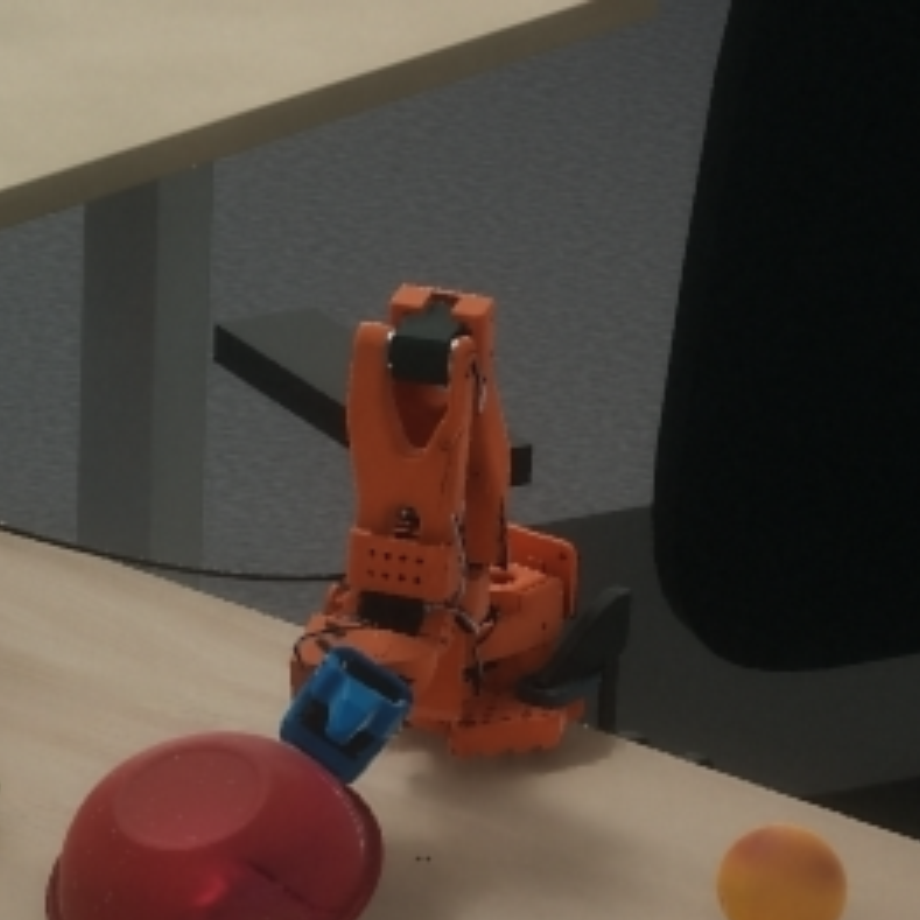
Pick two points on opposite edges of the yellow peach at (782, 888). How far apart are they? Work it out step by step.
Actual size ≈ 6.3 cm
Opposite edges: (717, 888), (846, 888)
Size in the image = 846 - 717 = 129 px
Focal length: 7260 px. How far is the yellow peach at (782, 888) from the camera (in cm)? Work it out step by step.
Depth = focal length * actual size / size in the image = 7260 * 6.3 / 129 = 354.6 cm
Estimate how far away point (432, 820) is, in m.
3.643
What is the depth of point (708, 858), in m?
3.619
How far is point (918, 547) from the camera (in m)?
4.323
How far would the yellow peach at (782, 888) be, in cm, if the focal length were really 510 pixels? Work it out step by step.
Depth = focal length * actual size / size in the image = 510 * 6.3 / 129 = 24.9 cm
